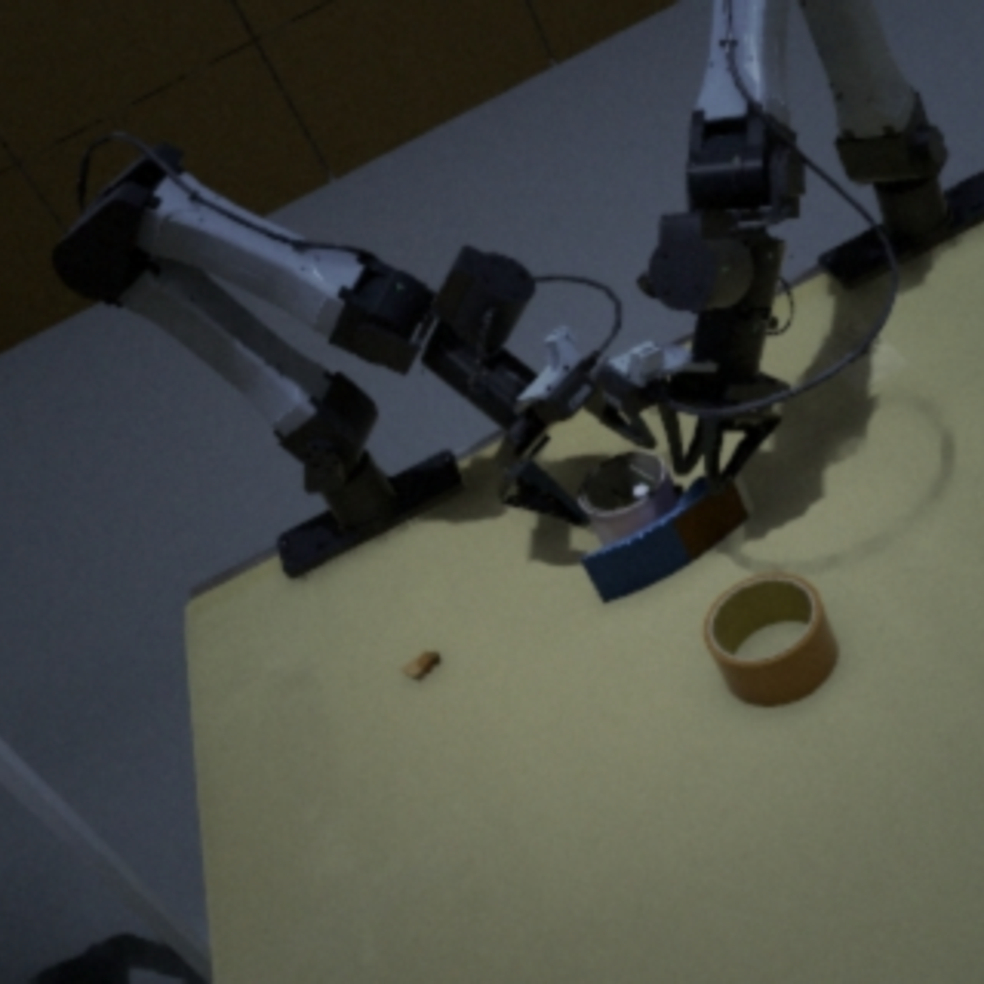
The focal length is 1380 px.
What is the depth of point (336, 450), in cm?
128.3
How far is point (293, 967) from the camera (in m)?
1.010
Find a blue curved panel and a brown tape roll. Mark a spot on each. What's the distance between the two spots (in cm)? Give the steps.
Blue curved panel: at (641, 561), depth: about 114.7 cm
Brown tape roll: at (785, 687), depth: about 100.2 cm
Offset in the image plane: about 12.9 cm
Depth offset = 114.7 - 100.2 = 14.5 cm
Distance = sqrt(offset in the image plane^2 + depth offset^2) = sqrt(12.9^2 + 14.5^2) = 19.4 cm
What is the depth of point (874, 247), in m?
1.384
